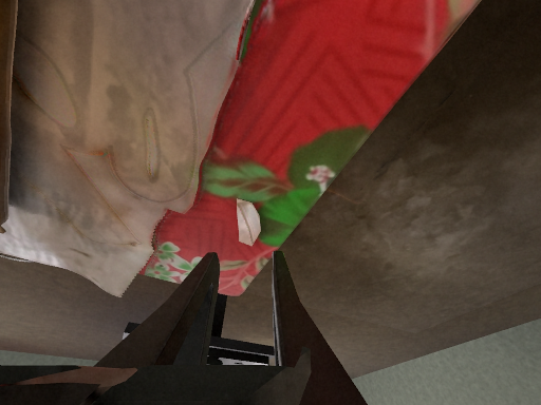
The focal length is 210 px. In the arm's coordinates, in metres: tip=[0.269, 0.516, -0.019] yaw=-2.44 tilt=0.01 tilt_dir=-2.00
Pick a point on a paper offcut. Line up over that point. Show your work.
Paper offcut: at (247, 212)
Spot straight below the gripper: (249, 220)
Offset right in the picture ≈ -0.001 m
Offset up in the picture ≈ 0.007 m
Picture right, in the arm's axes = (cos(yaw), sin(yaw)) = (cos(-2.44), sin(-2.44)) = (-0.764, -0.645)
Picture up, in the arm's axes = (-sin(yaw), cos(yaw)) = (0.645, -0.764)
Move = offset right · picture right + offset up · picture up = -0.001 · (-0.764, -0.645) + 0.007 · (0.645, -0.764) = (0.005, -0.005) m
New position = tip + move = (0.269, 0.516) + (0.005, -0.005) = (0.274, 0.511) m
Length of the move = √(0.005² + (-0.005)²) = 0.007 m
Lined up already (within 0.02 m)? 0.007 < 0.02, so yes
